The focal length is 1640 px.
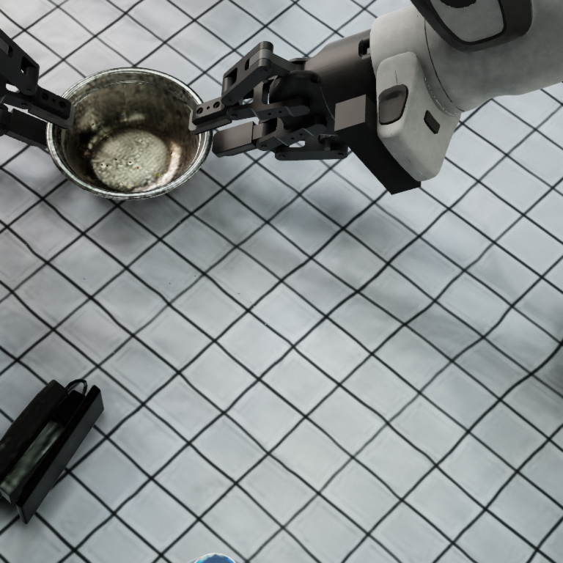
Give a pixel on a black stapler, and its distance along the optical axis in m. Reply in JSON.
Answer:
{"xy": [47, 417], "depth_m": 1.195}

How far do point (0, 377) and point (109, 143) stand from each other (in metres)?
0.233

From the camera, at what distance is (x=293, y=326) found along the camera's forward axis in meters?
1.277

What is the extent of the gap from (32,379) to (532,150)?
461 millimetres

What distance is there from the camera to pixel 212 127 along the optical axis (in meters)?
1.300

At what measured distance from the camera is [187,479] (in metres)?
1.204

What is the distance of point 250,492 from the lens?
3.937 feet

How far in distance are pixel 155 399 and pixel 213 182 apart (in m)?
0.207

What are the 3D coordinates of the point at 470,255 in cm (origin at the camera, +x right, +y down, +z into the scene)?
(15.2, -2.1, 132.0)

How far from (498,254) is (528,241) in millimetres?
28

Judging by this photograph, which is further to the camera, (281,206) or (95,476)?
(281,206)

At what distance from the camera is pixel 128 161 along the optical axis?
4.441 feet

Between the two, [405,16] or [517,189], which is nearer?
[405,16]

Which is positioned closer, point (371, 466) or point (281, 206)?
point (371, 466)

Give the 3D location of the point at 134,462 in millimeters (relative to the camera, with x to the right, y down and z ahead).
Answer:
(-108, 133, 1209)

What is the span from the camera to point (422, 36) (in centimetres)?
119.0

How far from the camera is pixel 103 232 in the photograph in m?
1.316

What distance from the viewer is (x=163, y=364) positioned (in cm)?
125.4
